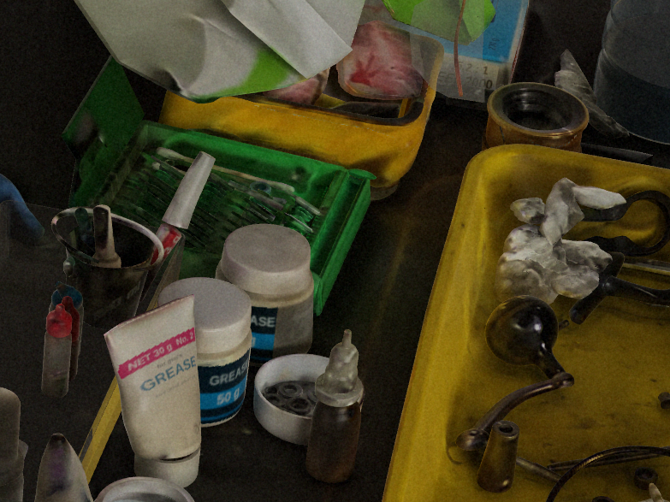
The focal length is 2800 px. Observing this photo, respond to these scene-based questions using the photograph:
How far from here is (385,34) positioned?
1.462 meters

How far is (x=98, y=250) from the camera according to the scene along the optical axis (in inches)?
51.06

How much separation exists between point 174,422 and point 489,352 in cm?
19.5

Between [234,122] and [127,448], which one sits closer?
[127,448]

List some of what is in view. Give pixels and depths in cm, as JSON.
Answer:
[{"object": "crumpled white tissue", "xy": [530, 257], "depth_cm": 135.4}, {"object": "white grease tube", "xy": [155, 410], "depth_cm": 119.8}, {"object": "handle sleeve", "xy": [504, 449], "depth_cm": 123.4}]

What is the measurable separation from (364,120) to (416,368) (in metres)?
0.202

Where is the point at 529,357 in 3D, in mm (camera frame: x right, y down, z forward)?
(91, 50, 1310)

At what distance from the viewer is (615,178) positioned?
1.410m

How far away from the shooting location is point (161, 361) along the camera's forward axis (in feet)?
3.933

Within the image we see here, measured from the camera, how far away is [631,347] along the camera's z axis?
4.439 ft

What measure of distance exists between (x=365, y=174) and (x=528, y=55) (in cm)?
20.4

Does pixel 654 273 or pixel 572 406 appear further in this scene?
pixel 654 273

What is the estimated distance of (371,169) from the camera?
4.676 feet

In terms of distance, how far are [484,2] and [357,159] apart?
121mm

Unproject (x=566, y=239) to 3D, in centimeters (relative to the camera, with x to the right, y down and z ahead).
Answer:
(11.8, -0.6, 142.1)

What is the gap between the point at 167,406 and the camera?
3.943ft

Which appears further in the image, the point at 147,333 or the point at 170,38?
the point at 170,38

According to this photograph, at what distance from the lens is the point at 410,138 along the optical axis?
4.605 feet
